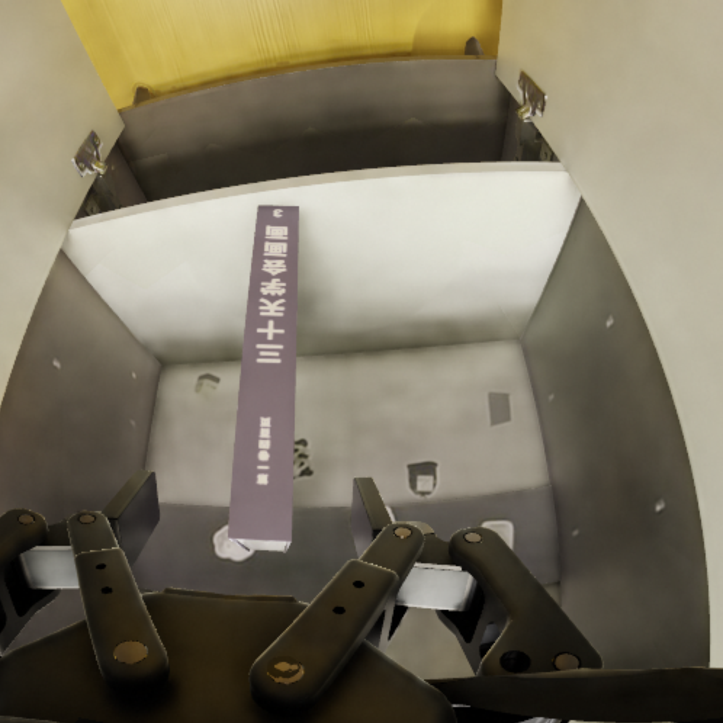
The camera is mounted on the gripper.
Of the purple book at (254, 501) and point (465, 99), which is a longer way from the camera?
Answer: Point (465, 99)
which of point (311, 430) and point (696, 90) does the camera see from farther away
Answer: Point (311, 430)
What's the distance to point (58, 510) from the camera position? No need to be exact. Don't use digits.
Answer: Thirty-two centimetres
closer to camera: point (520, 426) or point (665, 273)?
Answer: Point (665, 273)
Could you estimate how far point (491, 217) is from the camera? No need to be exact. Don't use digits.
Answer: Thirty-six centimetres
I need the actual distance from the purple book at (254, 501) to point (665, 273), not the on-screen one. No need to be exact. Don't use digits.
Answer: Twenty-eight centimetres
